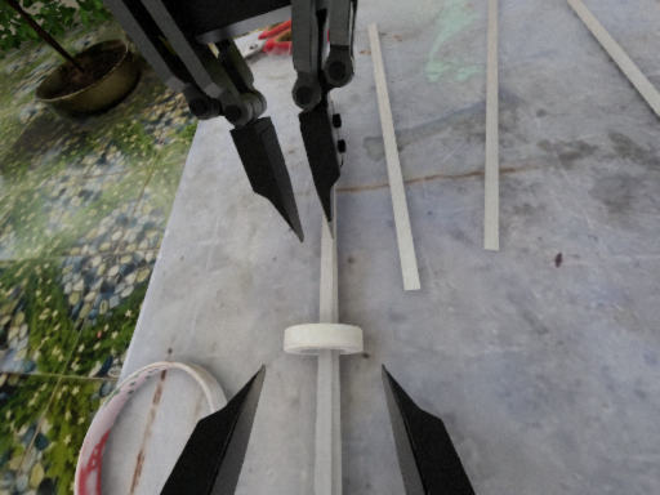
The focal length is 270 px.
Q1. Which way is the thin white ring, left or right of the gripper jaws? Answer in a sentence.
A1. I'm going with left.

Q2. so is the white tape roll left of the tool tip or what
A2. no

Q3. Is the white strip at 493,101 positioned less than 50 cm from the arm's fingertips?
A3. yes

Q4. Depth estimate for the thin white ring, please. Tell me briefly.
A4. Estimated at 15.3 cm.

